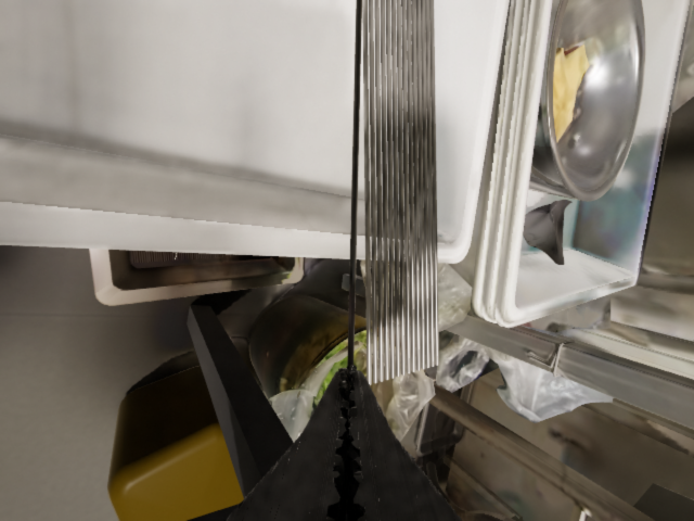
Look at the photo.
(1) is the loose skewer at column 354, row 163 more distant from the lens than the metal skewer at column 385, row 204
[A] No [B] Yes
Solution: A
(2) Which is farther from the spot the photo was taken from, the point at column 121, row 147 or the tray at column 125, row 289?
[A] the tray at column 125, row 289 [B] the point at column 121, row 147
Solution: A
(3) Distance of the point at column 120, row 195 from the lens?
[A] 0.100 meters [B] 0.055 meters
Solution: A
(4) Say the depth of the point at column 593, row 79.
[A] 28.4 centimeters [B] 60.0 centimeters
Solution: A
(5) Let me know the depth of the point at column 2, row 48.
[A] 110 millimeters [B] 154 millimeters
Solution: A
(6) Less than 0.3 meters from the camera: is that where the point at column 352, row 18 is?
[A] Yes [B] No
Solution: A
